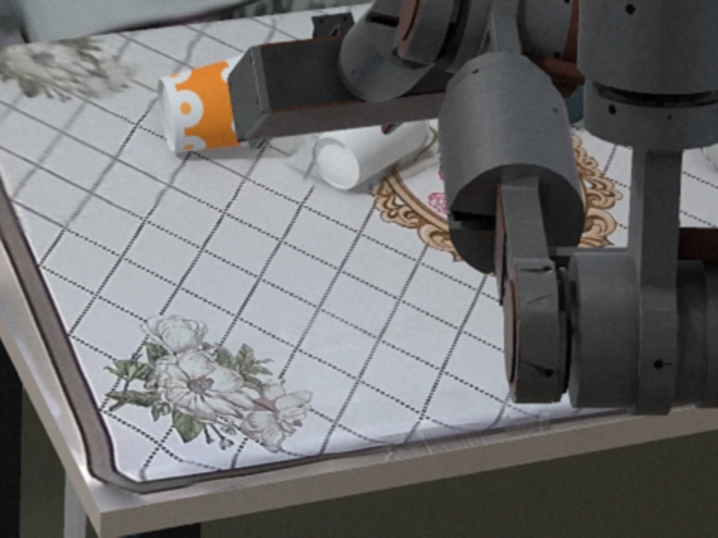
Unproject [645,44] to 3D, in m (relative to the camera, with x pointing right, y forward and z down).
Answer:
(0.135, 1.542, -0.106)

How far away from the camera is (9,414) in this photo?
9.887 feet

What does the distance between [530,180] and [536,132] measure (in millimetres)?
39

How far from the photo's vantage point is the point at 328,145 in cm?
276.6

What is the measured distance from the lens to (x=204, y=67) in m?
2.797

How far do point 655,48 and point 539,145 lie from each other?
190 millimetres

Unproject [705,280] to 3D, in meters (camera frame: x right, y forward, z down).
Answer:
(0.171, 1.610, 0.006)

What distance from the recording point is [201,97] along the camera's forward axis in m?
2.774

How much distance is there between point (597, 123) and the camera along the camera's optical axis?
5.173ft

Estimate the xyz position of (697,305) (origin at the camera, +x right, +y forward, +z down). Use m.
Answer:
(0.166, 1.604, 0.018)

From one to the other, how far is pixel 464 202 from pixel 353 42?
28.0 cm

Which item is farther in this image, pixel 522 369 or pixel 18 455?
pixel 18 455

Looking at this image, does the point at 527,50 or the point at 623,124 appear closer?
the point at 623,124

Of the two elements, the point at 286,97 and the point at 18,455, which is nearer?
the point at 286,97

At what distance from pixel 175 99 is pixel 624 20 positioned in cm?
126.2

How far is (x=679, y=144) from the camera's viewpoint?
61.53 inches

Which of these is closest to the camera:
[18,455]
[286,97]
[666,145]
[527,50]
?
[666,145]

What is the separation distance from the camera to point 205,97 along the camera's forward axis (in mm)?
2774

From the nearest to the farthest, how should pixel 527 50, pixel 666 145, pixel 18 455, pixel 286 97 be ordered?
pixel 666 145
pixel 527 50
pixel 286 97
pixel 18 455

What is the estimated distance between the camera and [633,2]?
1.537 meters

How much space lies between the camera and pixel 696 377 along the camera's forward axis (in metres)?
1.609

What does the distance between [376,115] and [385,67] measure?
13.6cm

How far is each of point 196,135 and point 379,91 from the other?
31.63 inches
